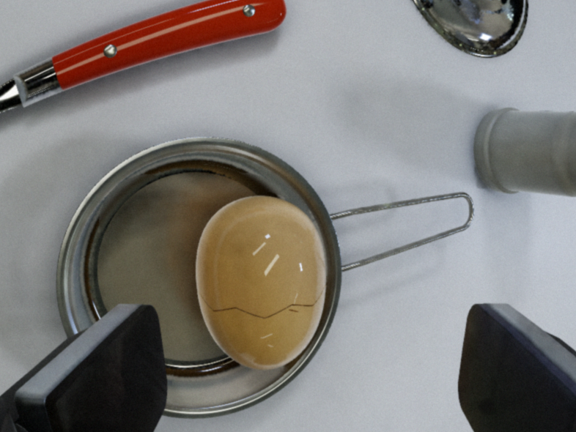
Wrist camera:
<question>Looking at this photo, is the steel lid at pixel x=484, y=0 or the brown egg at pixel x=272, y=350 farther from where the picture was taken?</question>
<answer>steel lid</answer>
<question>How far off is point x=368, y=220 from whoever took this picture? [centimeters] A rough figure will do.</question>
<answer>19</answer>
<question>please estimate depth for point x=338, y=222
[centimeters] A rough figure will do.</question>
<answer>18</answer>
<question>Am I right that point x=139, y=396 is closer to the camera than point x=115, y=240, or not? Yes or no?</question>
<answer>yes</answer>
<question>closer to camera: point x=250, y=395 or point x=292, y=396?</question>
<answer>point x=250, y=395</answer>
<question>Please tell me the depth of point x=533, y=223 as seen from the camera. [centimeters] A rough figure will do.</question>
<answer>23</answer>
